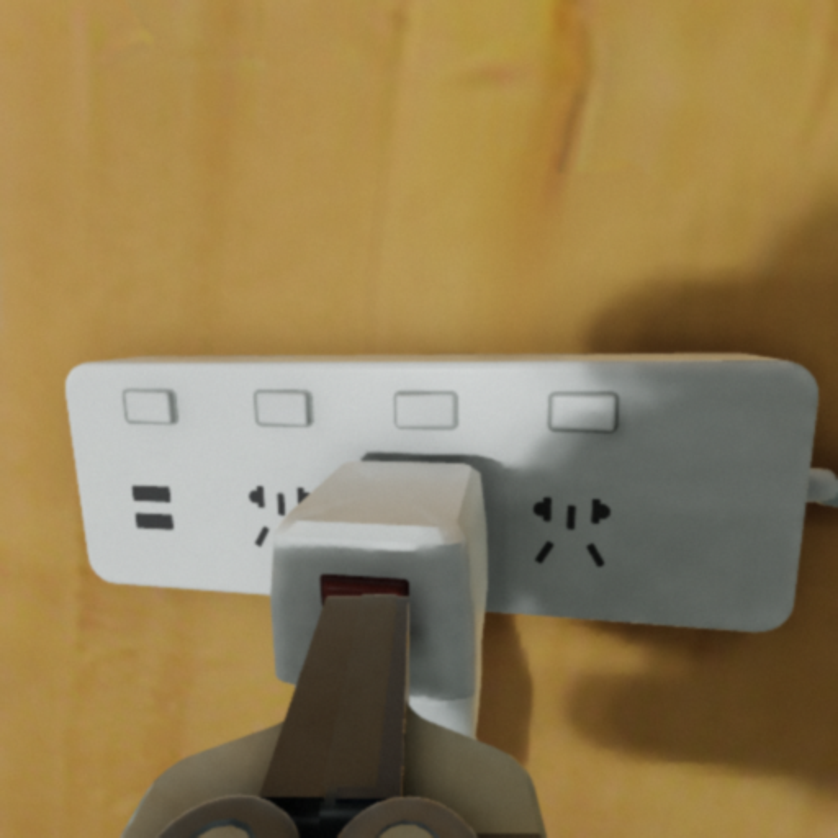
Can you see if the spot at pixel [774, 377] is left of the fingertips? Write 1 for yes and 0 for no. 0
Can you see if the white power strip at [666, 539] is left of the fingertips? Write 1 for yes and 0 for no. 0
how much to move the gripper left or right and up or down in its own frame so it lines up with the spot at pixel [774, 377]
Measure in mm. right by 94 mm, up by 37 mm
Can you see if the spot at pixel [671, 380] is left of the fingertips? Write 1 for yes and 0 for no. 0
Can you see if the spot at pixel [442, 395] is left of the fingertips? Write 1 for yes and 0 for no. 0
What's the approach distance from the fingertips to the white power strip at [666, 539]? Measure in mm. 59 mm
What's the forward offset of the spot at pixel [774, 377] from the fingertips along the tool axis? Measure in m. 0.055 m
